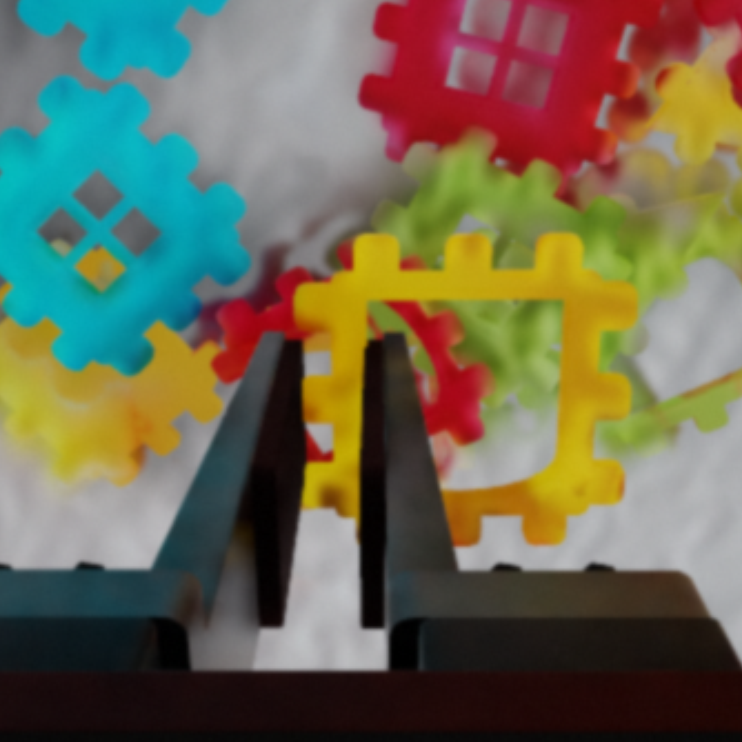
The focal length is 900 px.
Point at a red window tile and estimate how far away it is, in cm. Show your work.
Location: (423, 69)
Opposite edges: (375, 12), (639, 72)
Size in the image = sqrt((639 - 375)^2 + (72 - 12)^2) = 271 px
True size: about 5.5 cm
Depth = focal length * true size / size in the image = 900 * 5.5 / 271 = 18.3 cm
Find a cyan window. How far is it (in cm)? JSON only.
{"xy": [154, 5], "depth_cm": 17.7}
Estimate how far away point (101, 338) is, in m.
0.20
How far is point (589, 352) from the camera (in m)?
0.14
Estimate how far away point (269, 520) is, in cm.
10.7
